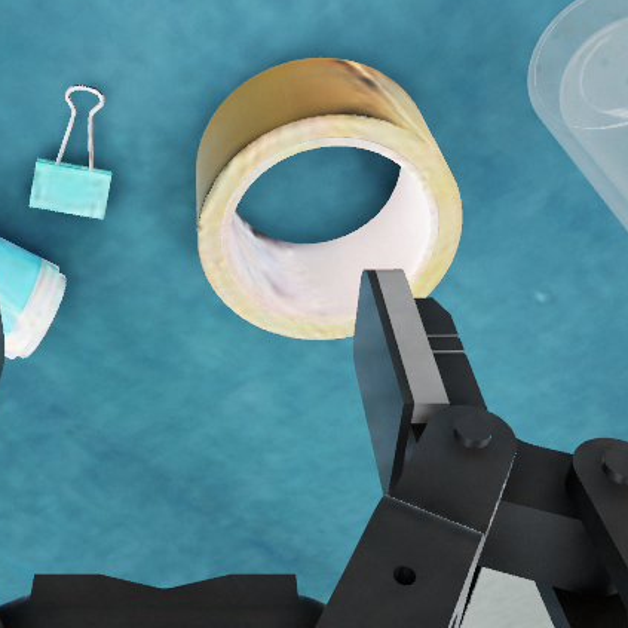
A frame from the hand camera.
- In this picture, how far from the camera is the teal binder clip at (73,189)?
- 0.380m
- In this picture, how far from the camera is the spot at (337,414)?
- 0.469m
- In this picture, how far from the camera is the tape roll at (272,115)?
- 0.326m
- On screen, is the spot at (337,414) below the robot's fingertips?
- yes
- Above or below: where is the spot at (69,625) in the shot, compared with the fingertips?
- below
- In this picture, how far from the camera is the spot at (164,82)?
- 0.364m
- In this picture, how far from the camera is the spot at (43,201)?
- 0.379m
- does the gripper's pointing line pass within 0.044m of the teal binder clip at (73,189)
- no
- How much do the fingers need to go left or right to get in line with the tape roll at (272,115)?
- 0.030m right
